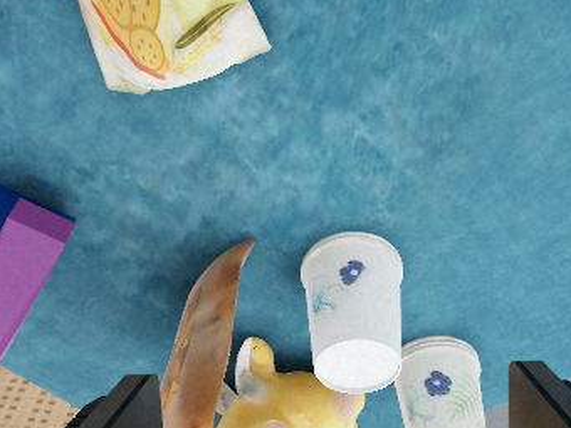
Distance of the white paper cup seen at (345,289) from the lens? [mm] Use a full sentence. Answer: In this image, the depth of the white paper cup seen at (345,289) is roughly 373 mm.
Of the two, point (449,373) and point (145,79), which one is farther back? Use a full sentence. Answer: Looking at point (449,373) and point (145,79), the one further back is point (449,373).
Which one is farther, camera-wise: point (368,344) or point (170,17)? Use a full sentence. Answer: Given point (368,344) and point (170,17), the farther one from the lens is point (368,344).
